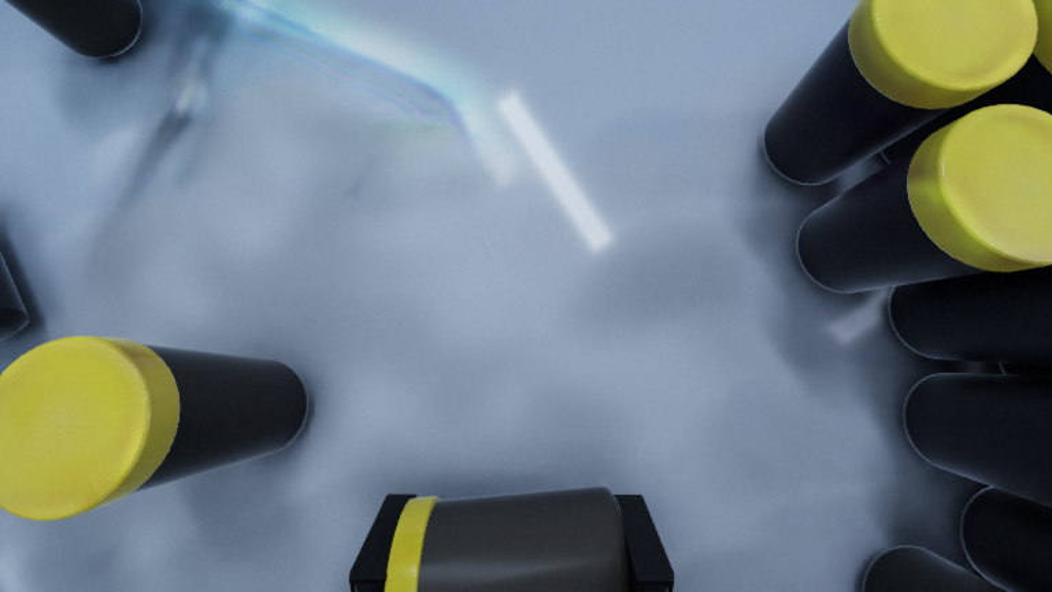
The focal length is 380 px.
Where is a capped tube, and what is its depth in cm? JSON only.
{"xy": [966, 211], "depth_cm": 6.9}
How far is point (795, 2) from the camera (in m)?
0.132
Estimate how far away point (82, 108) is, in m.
0.129
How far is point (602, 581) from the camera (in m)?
0.077
